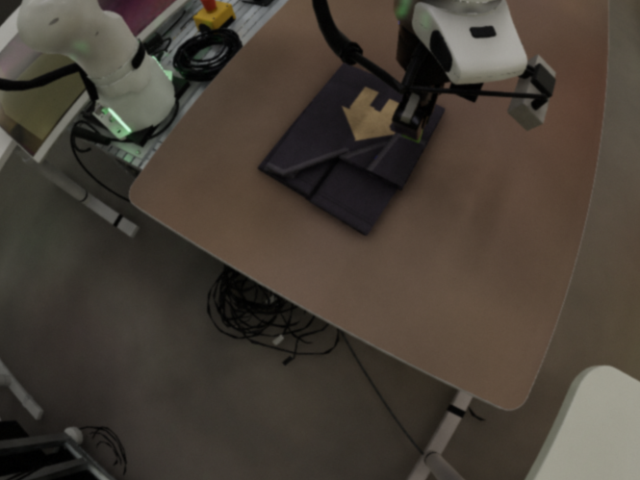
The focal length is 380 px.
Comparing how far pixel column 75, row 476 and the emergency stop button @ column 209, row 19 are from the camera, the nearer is the emergency stop button @ column 209, row 19.
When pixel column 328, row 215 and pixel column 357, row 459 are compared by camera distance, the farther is pixel column 357, row 459.
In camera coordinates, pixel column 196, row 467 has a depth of 114.1 centimeters.
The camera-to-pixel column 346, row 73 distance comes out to 52.0 centimeters.
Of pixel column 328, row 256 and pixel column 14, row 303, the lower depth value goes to pixel column 328, row 256.
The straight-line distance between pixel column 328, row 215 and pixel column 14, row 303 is 176.7 centimeters.
